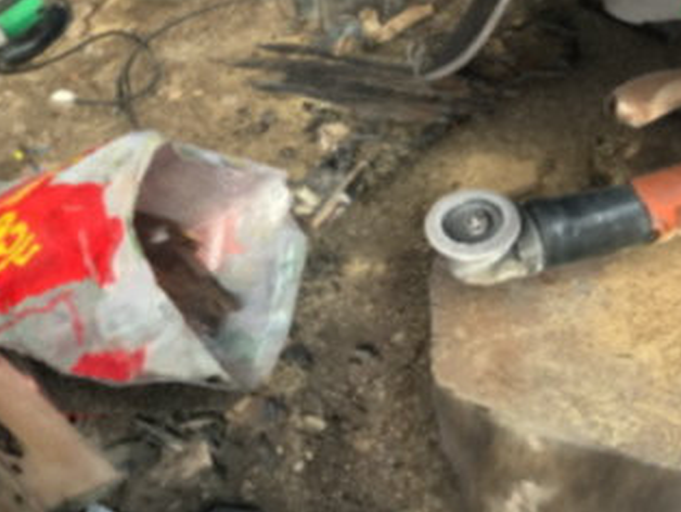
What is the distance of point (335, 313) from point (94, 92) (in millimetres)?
670

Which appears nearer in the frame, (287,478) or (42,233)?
(42,233)

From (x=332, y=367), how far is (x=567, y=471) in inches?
11.69

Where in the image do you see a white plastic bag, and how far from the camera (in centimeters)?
(61, 311), 67.5 centimeters

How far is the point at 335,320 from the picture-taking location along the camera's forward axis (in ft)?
2.58

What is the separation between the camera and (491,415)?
52.1cm

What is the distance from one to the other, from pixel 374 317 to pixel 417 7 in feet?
2.02

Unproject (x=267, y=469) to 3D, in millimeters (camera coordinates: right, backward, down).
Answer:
(-78, -697, 224)

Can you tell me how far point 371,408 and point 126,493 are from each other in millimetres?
279

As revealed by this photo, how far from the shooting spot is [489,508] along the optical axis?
58.7cm

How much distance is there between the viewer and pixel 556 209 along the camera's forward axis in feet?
1.78

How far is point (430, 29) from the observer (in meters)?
1.08

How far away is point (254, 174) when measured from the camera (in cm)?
79.6

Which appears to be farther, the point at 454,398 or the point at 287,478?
the point at 287,478

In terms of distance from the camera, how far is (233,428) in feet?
2.38

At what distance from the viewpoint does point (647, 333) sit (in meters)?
0.53

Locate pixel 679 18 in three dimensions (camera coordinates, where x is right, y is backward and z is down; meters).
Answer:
(0.518, -0.965, -0.365)

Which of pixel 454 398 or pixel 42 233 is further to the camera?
pixel 42 233
